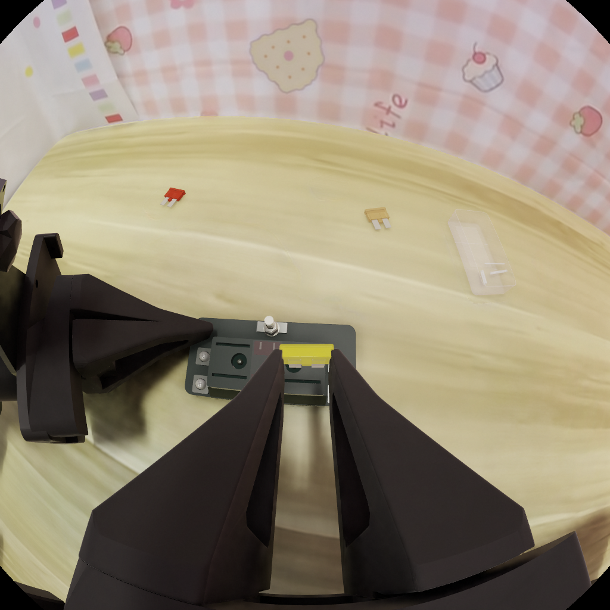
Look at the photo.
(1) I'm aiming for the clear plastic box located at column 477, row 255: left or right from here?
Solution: Right, judging by the image.
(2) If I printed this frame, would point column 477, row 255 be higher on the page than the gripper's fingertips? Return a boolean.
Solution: True.
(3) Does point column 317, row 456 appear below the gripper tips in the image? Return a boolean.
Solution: True.
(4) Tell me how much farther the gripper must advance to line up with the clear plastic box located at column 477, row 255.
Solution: I'd say 11.4 centimetres.
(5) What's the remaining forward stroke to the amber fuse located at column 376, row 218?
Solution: About 13.3 centimetres.
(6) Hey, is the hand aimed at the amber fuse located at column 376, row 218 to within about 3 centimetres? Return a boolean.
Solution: False
